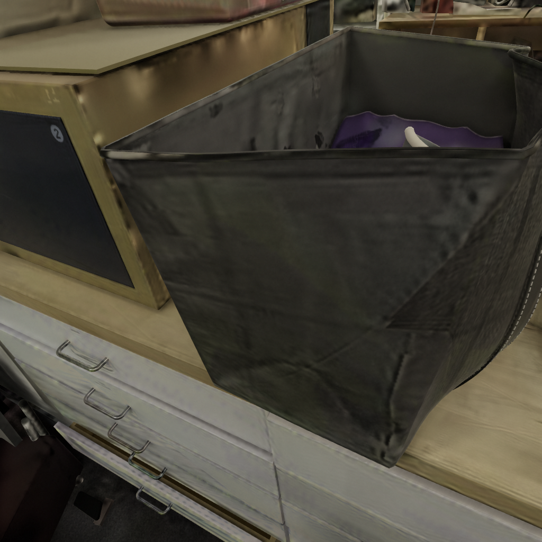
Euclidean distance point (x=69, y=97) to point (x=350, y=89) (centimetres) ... 38
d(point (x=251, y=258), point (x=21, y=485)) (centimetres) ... 118
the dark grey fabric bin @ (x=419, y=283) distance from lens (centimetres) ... 27
